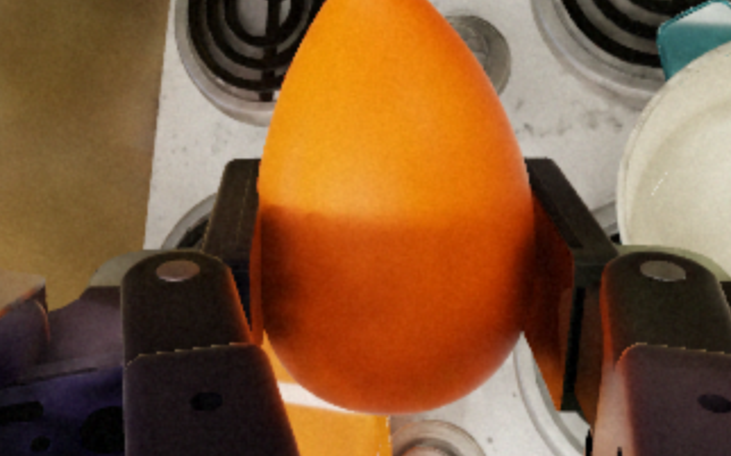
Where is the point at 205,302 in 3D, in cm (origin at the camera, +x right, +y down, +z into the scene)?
(-1.6, 0.7, 8.8)

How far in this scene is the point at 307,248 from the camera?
113 millimetres

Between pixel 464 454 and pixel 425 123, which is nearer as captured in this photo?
pixel 425 123

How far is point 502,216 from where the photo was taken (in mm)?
114

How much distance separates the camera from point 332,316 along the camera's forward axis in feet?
0.374

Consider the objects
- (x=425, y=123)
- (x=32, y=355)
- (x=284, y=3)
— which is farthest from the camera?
(x=284, y=3)

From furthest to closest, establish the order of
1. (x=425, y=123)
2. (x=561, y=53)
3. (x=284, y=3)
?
(x=284, y=3) → (x=561, y=53) → (x=425, y=123)

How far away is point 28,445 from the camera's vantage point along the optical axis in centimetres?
8.9

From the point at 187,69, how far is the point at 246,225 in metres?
0.392

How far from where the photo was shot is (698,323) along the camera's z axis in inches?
3.41

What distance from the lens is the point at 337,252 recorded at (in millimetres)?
111

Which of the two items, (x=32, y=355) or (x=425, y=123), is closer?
(x=32, y=355)

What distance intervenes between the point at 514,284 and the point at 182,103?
405 mm

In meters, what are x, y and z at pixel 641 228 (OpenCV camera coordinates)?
(0.108, -0.001, 0.359)

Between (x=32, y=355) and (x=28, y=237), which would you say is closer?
(x=32, y=355)

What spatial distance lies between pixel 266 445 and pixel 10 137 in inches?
15.16

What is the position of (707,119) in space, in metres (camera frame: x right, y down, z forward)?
(0.136, -0.044, 0.360)

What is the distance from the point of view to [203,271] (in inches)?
3.71

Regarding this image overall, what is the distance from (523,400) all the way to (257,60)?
0.211m

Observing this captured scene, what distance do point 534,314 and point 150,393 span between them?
0.069m

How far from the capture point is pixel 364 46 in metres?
0.109

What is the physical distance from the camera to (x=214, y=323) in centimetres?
8.5
